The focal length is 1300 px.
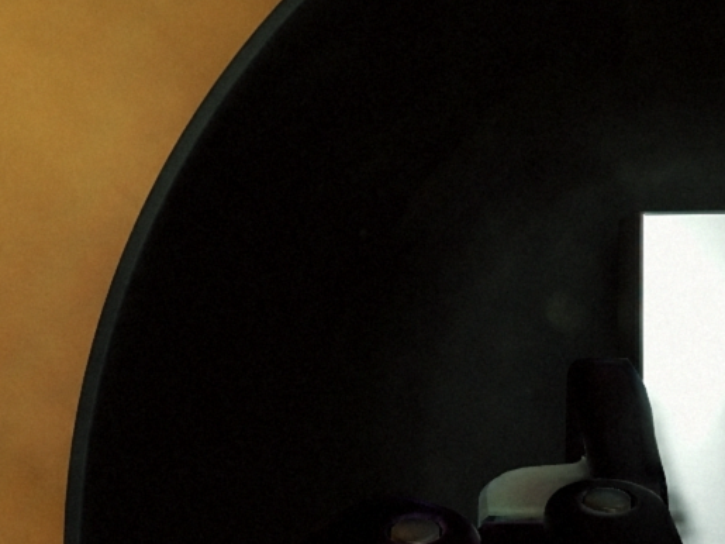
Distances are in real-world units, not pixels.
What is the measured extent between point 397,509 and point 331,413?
68mm

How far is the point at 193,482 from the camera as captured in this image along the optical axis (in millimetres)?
165

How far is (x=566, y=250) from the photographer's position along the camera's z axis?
0.196 m

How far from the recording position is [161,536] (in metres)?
0.157

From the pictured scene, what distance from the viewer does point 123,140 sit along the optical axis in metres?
0.200

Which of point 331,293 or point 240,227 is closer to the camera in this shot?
point 240,227

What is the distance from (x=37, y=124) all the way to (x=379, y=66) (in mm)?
63

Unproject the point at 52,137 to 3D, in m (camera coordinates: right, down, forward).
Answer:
(-0.047, -0.020, 0.200)

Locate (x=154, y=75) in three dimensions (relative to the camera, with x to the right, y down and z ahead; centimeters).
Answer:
(-3.2, -3.0, 20.0)

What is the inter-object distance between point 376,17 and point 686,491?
0.068m

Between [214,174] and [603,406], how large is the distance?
0.051 metres

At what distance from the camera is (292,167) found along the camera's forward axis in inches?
6.43

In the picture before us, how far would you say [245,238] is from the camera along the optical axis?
162 millimetres

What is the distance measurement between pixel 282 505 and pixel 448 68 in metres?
0.064

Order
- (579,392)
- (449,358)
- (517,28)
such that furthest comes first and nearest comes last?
(449,358) → (517,28) → (579,392)

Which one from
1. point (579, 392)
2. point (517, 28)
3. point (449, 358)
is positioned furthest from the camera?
point (449, 358)

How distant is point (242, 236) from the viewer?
0.161 metres

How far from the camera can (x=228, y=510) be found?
0.173 meters

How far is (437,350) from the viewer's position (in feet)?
0.641

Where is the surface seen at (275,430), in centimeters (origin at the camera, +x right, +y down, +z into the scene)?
(-1.2, 2.2, 18.1)

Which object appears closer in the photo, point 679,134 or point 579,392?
point 579,392

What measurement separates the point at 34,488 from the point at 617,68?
0.353 ft
